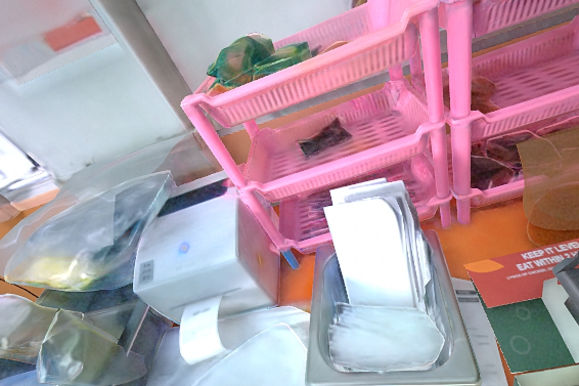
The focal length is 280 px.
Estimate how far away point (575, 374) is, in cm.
27.5
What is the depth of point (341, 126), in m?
0.533
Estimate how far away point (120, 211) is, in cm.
44.3
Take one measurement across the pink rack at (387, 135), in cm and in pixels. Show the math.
Physical size ≈ 29.0 cm
Opposite edges: (241, 195), (442, 93)
Apparent size = √((442 - 241)² + (195 - 93)²) = 225 px
